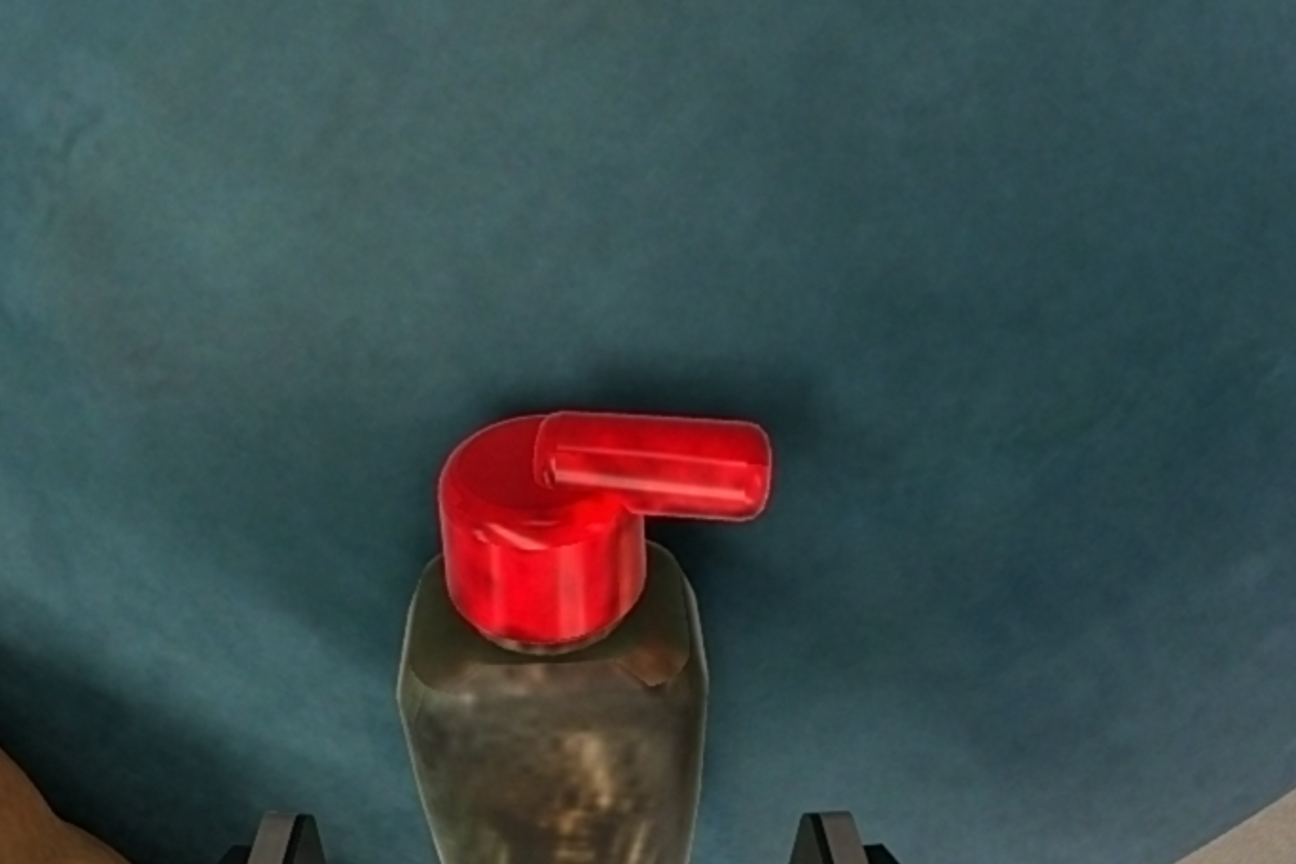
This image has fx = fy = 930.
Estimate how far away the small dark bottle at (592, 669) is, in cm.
13.3
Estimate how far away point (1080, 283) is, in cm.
11.7
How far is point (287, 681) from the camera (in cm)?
17.2
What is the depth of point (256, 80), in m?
0.100
